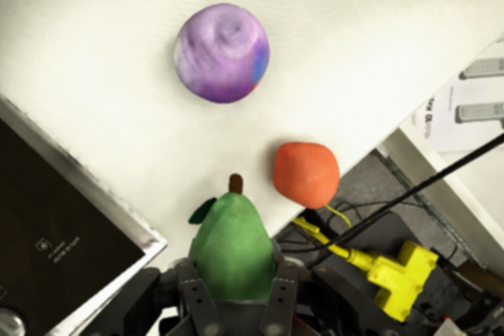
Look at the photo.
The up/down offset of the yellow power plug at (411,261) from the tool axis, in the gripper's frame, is 9.0 centimetres down.
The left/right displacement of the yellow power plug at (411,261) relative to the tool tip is 25.0 centimetres right.
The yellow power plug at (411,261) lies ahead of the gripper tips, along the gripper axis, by 13.8 centimetres.
